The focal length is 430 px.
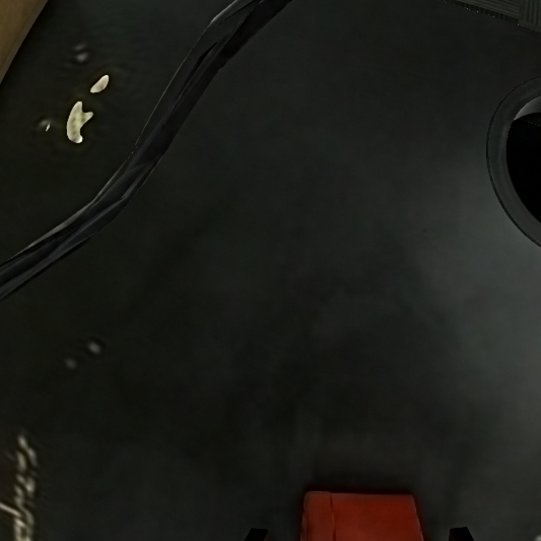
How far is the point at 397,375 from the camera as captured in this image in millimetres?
158

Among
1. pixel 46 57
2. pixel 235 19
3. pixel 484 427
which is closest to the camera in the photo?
pixel 235 19

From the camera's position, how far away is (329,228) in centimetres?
16.7

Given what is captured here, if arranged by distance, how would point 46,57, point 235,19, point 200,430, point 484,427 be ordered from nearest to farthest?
point 235,19 < point 484,427 < point 200,430 < point 46,57

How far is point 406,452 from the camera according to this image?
155 mm

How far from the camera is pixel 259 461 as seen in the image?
16.6cm

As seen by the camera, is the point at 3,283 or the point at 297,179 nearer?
the point at 3,283

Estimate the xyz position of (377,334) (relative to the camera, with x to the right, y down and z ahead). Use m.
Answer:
(0.040, 0.025, 0.161)

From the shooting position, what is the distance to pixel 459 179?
6.22 inches

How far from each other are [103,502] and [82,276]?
0.353 ft

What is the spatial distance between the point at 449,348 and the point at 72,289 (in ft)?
0.544

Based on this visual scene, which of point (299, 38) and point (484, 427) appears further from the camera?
point (299, 38)

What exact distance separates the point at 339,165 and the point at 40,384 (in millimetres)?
175

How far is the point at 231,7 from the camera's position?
0.221 ft

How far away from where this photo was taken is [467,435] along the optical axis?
150 millimetres

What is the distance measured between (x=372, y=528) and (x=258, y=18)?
6.37 inches

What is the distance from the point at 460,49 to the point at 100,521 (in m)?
0.280

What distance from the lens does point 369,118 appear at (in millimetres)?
167

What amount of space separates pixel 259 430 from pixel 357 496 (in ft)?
0.155

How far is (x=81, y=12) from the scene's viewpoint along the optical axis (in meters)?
0.206

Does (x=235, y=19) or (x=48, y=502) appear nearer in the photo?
(x=235, y=19)

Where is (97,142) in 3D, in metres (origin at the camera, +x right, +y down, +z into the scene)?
(-0.085, -0.059, 0.193)

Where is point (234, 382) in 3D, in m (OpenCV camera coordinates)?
(-0.015, 0.045, 0.171)
